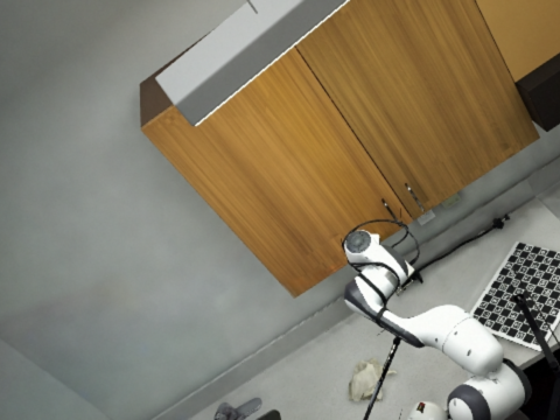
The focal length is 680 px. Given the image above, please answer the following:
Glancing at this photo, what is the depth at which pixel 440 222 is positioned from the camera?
8.500 ft

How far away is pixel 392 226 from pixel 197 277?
788mm

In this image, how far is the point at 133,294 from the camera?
249.9 cm

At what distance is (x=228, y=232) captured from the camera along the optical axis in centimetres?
243.7

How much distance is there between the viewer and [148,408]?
110.46 inches

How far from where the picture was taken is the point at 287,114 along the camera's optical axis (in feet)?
6.11

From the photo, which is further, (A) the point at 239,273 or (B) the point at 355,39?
(A) the point at 239,273

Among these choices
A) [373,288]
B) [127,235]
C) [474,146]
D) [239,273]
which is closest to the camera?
[373,288]

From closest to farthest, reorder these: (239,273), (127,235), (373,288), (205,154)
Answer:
(373,288), (205,154), (127,235), (239,273)

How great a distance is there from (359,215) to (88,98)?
90.7 centimetres

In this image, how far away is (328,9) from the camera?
1.06m

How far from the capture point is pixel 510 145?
204.9 centimetres

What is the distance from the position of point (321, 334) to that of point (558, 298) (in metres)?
0.95

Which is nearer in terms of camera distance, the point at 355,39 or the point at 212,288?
the point at 355,39

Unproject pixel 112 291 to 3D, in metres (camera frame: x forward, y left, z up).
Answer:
(2.474, 0.606, -0.294)

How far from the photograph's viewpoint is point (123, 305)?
2514 millimetres

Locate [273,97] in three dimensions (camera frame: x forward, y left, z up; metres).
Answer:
(1.828, 0.017, 0.303)

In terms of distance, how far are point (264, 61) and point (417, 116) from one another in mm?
972

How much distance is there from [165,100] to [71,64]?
0.38m

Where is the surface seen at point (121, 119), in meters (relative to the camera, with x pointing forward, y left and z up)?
(2.148, 0.497, 0.285)

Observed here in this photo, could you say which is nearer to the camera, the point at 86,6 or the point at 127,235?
the point at 86,6

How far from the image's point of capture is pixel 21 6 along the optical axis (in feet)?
6.31

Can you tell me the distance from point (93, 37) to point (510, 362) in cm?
144.8
